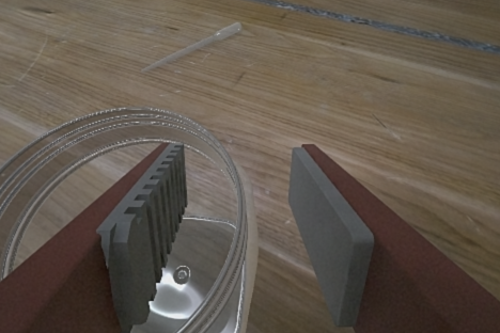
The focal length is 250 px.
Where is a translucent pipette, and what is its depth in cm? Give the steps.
Location: (186, 50)
Endpoints: (141, 71), (241, 25)
Apparent size = √((241 - 141)² + (71 - 25)²) = 110 px
Real size ≈ 15.1 cm
Distance = focal length × real size / apparent size = 250 × 15.1 / 110 = 34.3 cm
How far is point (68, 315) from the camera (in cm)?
2.7
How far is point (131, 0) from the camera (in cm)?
41.0
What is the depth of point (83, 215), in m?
0.038
